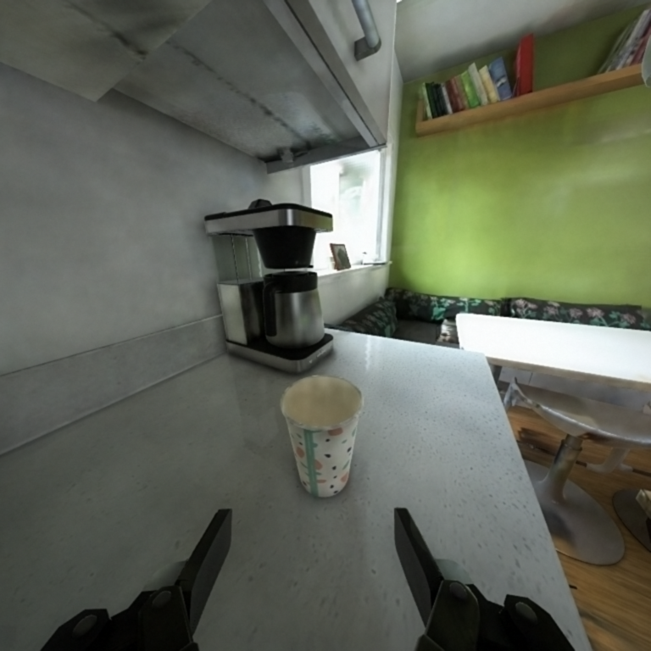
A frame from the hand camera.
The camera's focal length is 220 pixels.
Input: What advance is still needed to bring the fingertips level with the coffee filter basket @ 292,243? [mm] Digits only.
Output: 291
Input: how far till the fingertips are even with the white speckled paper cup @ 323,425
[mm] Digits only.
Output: 157
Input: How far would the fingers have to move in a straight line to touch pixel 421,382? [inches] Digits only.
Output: 14.7
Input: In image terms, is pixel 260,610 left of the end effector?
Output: yes
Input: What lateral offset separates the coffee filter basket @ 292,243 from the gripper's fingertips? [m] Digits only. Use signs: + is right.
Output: -0.064
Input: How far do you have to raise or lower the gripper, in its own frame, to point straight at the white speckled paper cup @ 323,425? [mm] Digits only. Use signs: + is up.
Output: -12
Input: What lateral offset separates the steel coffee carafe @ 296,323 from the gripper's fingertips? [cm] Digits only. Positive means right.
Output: -6.3
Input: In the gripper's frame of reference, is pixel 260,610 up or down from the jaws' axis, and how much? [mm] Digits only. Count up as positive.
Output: -104
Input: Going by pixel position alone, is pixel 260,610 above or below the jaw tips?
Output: below
